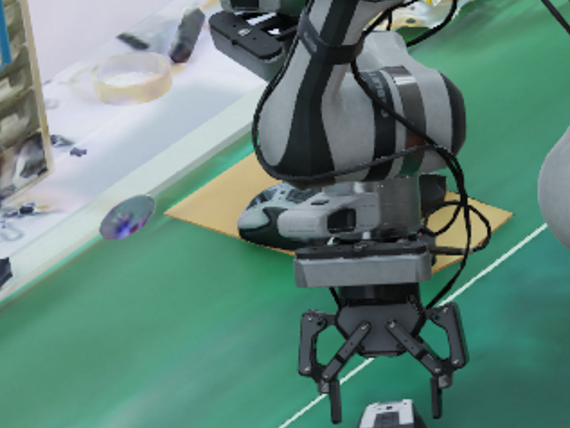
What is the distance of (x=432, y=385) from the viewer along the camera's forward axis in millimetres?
3746

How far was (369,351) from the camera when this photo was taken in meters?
3.754

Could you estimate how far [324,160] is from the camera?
359.7 cm

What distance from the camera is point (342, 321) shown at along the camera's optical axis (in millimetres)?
3756

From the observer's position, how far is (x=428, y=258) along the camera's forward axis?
3665 millimetres

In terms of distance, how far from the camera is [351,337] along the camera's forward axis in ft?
12.301

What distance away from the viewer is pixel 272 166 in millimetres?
3623

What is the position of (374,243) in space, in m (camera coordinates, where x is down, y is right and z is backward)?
(0.026, 0.080, -3.689)

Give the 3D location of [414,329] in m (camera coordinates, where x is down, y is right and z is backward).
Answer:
(0.105, 0.117, -3.746)

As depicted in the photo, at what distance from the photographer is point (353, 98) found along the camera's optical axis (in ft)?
11.836

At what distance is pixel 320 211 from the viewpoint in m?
3.692
